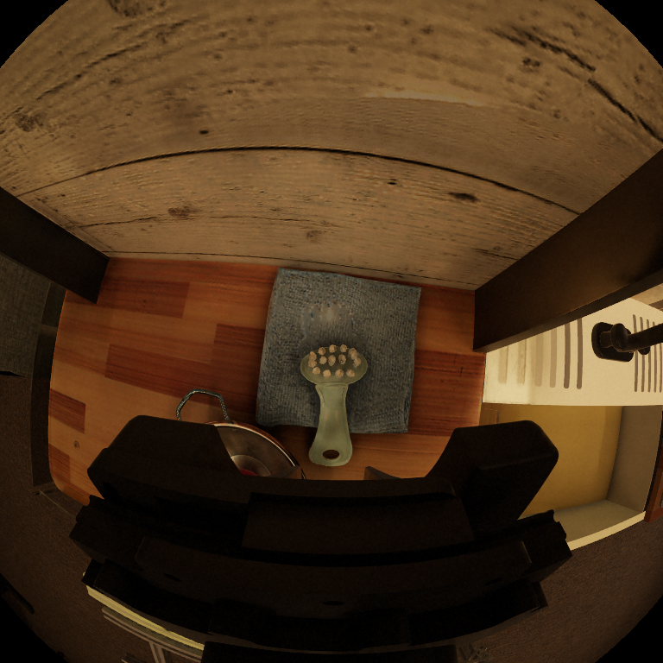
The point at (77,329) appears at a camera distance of 20.2 cm.
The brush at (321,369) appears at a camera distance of 17.4 cm.
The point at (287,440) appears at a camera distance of 18.6 cm.
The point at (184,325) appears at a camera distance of 20.0 cm.
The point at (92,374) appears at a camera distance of 19.5 cm.
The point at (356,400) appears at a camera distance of 18.2 cm.
